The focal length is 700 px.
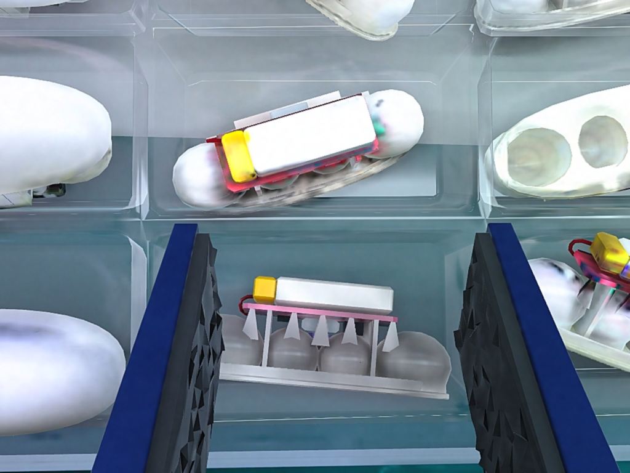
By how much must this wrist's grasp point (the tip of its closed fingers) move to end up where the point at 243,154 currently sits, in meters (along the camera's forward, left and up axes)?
(0.027, 0.019, 0.026)

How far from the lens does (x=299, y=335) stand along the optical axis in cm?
15.2

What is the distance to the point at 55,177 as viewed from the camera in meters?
0.139

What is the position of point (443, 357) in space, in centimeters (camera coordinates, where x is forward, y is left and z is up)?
(15.3, -2.8, -2.6)

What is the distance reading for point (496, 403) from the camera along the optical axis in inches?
3.74

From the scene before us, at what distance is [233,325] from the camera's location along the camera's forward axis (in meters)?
0.152

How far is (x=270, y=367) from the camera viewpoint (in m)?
0.147

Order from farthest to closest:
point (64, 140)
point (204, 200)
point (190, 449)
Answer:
point (204, 200)
point (64, 140)
point (190, 449)

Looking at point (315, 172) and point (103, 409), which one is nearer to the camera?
point (103, 409)

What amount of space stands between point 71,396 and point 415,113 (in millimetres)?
93

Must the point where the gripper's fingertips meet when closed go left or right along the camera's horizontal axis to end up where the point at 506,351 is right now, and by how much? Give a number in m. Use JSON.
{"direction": "right", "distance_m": 0.021}

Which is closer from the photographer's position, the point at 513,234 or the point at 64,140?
the point at 513,234

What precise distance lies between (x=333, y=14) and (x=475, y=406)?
7.9 centimetres

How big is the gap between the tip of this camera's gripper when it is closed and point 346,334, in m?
0.037

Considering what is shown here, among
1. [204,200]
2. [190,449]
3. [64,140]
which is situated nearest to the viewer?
[190,449]

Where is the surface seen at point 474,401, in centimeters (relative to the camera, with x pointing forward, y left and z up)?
(11.1, -2.5, -2.6)

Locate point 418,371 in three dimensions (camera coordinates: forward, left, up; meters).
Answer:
(0.150, -0.022, -0.029)

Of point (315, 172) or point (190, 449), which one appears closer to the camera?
point (190, 449)

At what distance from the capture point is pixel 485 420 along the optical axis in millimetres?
103

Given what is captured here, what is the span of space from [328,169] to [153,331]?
3.04 inches

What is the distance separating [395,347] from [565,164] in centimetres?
5.4

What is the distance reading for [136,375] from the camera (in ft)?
0.284

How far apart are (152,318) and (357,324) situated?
7.5cm

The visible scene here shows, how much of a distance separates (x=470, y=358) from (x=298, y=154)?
57 millimetres

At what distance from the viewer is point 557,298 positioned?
0.487 feet

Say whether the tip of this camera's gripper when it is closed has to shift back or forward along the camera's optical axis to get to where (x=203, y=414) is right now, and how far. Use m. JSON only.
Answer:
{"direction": "back", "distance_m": 0.017}

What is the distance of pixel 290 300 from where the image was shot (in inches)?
6.08
